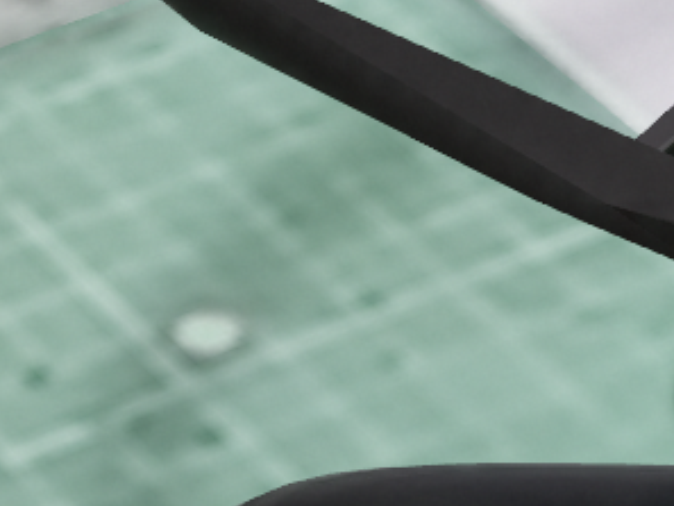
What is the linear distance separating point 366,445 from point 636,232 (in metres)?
0.189

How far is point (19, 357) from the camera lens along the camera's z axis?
536mm

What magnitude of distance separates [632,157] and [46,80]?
0.811 ft

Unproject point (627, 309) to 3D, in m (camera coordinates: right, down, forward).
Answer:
(0.030, 0.006, 0.539)

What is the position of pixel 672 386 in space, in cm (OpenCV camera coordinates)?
(3.3, 1.3, 52.8)

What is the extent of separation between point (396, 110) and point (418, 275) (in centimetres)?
21.8

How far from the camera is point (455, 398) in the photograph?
1.731 feet

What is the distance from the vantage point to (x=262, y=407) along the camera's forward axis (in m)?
0.527

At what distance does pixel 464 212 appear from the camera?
55.3cm

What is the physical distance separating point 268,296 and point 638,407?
4.2cm

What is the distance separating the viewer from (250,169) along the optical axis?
56.1 centimetres

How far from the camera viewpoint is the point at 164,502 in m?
0.516

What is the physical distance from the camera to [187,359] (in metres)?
0.534

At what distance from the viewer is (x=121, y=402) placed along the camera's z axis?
52.9 centimetres

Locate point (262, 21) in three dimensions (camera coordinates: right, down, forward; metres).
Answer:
(-0.005, -0.014, 0.323)

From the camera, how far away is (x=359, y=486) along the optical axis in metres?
0.471
